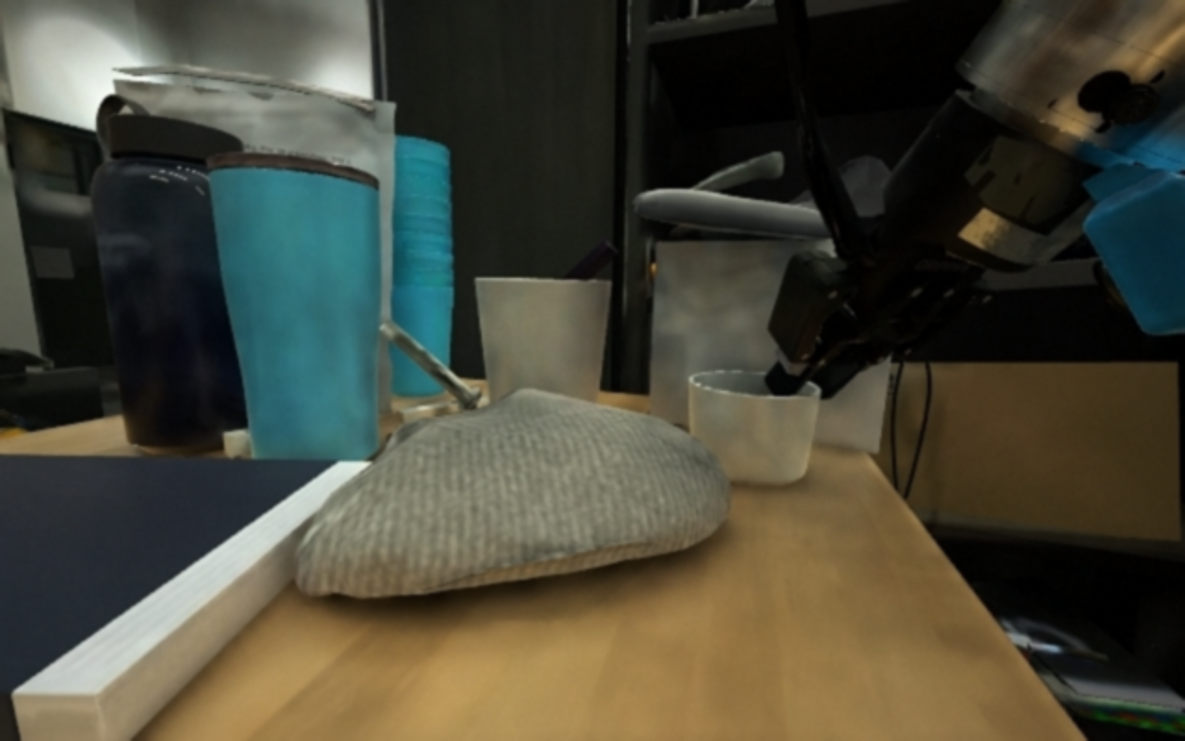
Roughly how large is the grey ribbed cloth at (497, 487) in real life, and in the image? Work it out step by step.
True size ≈ 16.9 cm
Endpoints: (316, 514), (716, 455)
Size in pixels = √((716 − 316)² + (514 − 455)²) = 404 px
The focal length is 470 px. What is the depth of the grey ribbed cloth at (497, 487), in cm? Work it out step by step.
Distance from the camera = focal length × true size ÷ size in pixels = 470 × 16.9 ÷ 404 = 19.7 cm
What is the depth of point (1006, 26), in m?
0.168
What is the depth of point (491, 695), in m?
0.134
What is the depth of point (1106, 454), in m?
0.683
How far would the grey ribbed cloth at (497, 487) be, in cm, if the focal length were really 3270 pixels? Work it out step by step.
Distance from the camera = focal length × true size ÷ size in pixels = 3270 × 16.9 ÷ 404 = 136.8 cm
